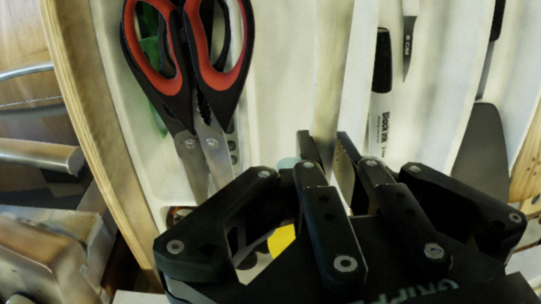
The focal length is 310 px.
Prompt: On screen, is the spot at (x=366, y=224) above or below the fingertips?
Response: Below.

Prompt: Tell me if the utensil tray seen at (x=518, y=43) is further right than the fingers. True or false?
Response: True.

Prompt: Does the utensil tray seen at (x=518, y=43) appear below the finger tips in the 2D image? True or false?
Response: False.

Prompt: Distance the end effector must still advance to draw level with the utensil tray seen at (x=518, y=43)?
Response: 8.7 centimeters.

